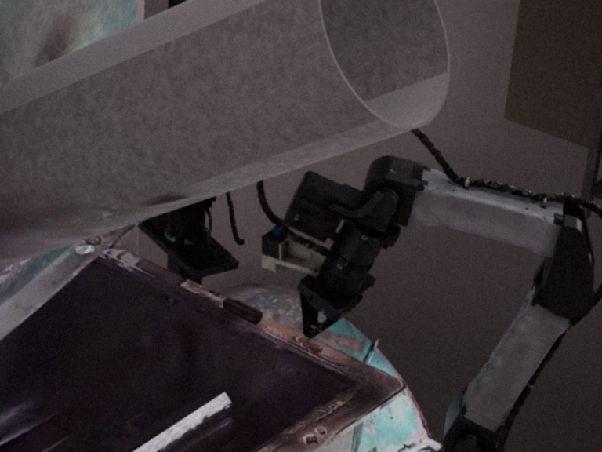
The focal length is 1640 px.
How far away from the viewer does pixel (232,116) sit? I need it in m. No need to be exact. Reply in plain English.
The depth is 1.7 metres.
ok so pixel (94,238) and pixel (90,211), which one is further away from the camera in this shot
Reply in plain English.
Looks like pixel (94,238).
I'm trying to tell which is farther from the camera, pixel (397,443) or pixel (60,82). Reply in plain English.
Pixel (397,443) sits farther back.
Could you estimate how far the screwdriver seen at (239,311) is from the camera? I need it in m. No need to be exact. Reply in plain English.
2.2 metres from the camera.
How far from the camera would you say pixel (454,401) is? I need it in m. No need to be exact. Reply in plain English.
I'd say 2.2 metres.
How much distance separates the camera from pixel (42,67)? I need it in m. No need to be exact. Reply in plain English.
Close to 2.0 metres.
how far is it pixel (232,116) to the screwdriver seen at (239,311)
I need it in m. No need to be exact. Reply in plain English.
0.5 metres
